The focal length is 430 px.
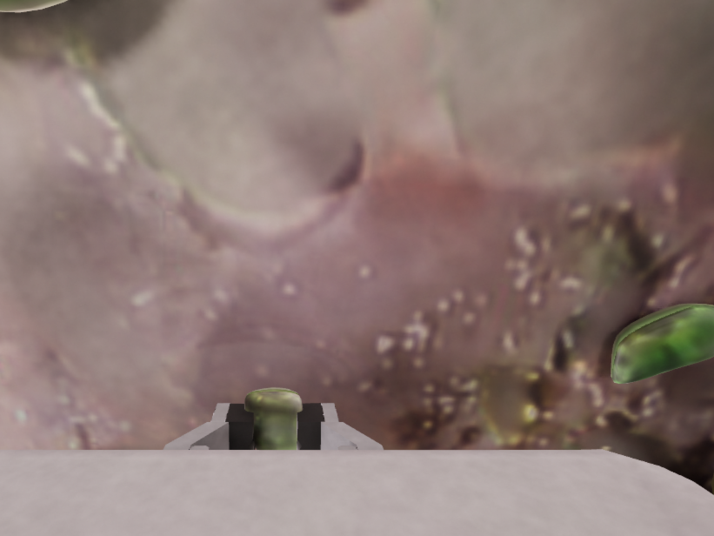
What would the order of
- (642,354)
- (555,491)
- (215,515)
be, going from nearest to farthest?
(215,515), (555,491), (642,354)

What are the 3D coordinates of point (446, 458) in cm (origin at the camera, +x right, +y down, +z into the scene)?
(2.0, 4.8, 11.8)

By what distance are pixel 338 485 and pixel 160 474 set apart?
43mm

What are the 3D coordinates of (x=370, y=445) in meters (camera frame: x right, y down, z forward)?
(0.002, 0.054, 0.137)

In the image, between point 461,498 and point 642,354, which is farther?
point 642,354

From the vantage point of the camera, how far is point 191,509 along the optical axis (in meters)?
0.090

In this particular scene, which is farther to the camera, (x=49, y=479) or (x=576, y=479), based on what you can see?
(x=576, y=479)

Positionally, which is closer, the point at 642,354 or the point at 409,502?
the point at 409,502

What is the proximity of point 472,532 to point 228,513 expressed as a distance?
50 mm

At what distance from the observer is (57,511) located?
85 mm

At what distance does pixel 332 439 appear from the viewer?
0.146m

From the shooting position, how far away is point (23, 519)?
0.081m

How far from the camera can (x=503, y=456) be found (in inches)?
4.82

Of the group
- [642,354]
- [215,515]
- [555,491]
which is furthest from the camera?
[642,354]

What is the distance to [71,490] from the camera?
0.091 metres

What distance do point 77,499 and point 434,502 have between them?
7.9cm

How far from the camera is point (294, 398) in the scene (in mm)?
155

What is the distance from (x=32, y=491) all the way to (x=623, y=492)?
0.135 metres

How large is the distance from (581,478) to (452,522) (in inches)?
1.51

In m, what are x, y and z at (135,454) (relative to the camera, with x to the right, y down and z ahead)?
(-0.060, 0.049, 0.107)

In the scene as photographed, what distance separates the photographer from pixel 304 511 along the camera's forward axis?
0.309ft

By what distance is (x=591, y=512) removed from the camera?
0.105 metres

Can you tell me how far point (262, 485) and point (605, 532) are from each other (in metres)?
0.071
